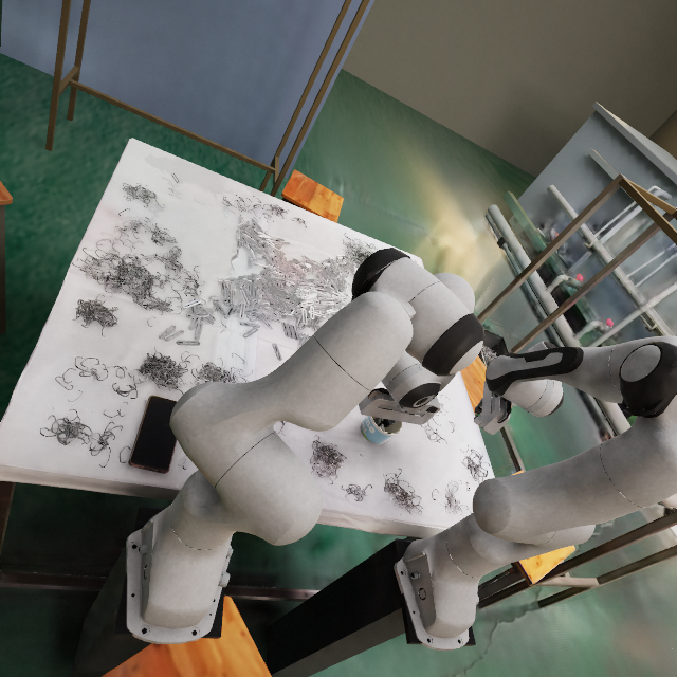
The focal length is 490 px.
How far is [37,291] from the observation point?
2019 mm

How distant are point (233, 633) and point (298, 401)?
665mm

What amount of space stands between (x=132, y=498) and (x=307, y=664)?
77.8 centimetres

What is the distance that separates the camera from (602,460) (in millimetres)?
755

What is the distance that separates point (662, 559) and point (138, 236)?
2.164m

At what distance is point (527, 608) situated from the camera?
219.2cm

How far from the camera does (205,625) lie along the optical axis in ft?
2.680

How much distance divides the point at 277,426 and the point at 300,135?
198.9 centimetres

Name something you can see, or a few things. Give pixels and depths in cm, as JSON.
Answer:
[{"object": "black phone", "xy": [162, 447], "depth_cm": 98.4}]

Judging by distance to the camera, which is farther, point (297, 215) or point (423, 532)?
point (297, 215)

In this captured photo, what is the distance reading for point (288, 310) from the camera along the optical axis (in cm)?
146.8

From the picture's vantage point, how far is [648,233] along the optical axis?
2.183 meters

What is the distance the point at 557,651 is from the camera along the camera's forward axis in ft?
6.971

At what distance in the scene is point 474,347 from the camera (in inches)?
26.18

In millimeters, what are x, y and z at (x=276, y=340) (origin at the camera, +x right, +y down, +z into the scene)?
(-173, 4, 1361)

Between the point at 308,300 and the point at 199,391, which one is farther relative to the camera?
the point at 308,300

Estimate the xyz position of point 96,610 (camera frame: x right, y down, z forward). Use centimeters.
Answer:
(-58.6, 66.1, 118.1)

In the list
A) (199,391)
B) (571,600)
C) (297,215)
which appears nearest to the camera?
(199,391)
